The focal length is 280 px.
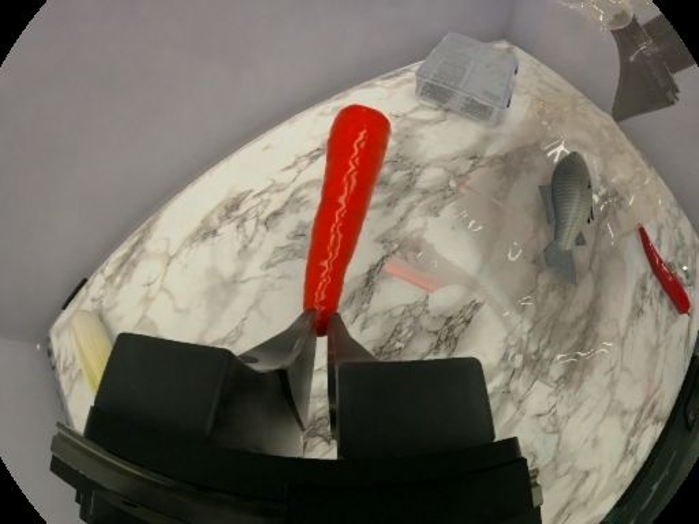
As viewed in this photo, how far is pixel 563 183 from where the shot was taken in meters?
0.256

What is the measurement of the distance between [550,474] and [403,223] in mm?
325

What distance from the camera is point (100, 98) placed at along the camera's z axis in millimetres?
155

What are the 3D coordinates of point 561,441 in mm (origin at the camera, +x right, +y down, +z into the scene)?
(224, 189, 185)

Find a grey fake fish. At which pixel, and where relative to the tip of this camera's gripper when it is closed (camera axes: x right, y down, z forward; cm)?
(560, 202), offset (26.2, -9.5, 11.5)

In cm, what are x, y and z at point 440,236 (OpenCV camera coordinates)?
(9.2, -2.6, 26.9)

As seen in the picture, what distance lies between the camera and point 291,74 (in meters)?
0.293

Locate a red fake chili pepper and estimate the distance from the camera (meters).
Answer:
(658, 273), 0.218 meters

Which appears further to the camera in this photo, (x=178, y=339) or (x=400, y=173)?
(x=400, y=173)

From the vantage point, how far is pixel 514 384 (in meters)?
0.214

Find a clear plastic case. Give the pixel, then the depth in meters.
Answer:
[463,68], 0.306 meters

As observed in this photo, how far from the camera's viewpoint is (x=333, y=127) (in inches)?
6.55

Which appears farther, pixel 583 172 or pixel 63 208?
pixel 583 172

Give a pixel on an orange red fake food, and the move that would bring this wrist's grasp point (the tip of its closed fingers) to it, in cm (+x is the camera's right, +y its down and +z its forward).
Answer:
(361, 137), offset (2.2, -10.2, 1.9)

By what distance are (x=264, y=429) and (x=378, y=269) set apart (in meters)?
0.219

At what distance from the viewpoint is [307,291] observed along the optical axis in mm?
145

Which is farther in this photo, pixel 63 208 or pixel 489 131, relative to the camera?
pixel 489 131

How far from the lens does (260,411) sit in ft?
0.152

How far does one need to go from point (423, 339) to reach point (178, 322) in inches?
9.95

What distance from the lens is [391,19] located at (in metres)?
0.290

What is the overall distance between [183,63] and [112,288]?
291 millimetres
